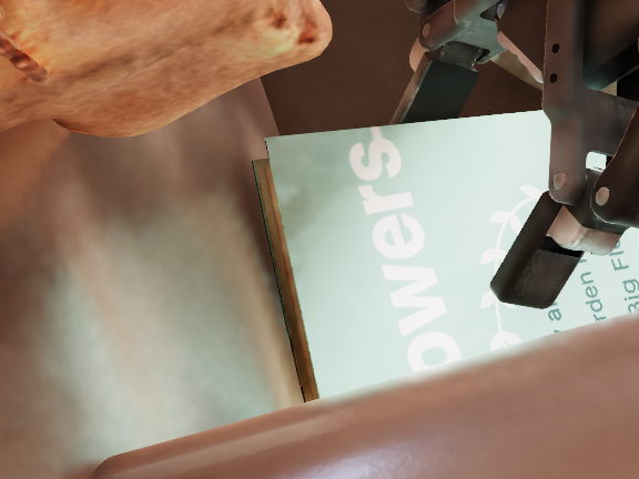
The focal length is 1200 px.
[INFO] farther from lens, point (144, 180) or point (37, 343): point (144, 180)
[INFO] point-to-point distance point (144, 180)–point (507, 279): 113mm
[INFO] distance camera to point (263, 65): 259mm
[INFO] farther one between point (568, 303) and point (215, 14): point (568, 303)
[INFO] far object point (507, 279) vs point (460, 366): point (507, 279)
